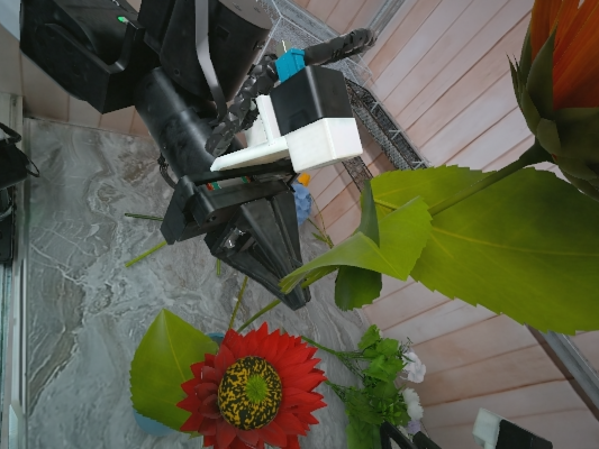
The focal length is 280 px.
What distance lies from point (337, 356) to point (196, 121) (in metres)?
0.627

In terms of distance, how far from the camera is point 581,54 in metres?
0.066

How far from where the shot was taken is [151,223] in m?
0.592

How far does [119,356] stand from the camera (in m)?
0.431

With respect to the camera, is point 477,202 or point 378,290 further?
point 477,202

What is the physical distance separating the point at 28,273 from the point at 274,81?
517 mm

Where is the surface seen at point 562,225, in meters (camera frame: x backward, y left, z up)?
(-0.121, -0.112, 0.000)

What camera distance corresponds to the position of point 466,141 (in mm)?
657

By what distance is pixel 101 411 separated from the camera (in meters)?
0.384

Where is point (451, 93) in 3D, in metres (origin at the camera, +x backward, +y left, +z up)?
(-0.678, -0.365, 0.317)

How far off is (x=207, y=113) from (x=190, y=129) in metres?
0.023

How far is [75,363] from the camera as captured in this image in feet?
1.303

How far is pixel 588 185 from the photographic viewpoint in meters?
0.080

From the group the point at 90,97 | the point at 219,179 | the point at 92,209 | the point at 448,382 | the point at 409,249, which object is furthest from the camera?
the point at 448,382

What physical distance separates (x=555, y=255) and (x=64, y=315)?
1.884 ft

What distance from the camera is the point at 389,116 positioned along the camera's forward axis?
2.437 feet

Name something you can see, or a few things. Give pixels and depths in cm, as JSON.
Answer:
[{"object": "orange sunflower stem", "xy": [571, 78], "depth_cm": 6.9}, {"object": "red flower", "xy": [228, 395], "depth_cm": 17.7}]

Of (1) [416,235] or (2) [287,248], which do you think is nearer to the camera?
(1) [416,235]
